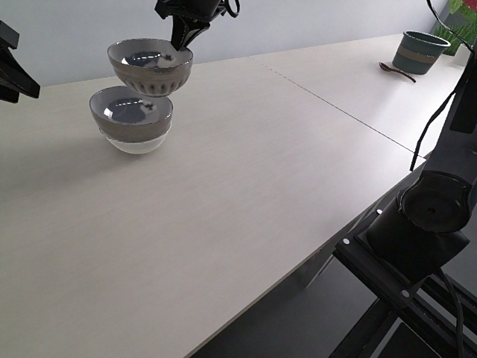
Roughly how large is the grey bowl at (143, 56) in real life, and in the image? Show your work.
Real size ≈ 12.6 cm
Edges: (112, 67), (191, 67)
Size in pixels = 191 - 112 = 79 px
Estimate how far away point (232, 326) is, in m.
1.00
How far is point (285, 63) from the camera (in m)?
1.01
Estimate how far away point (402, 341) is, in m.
0.33
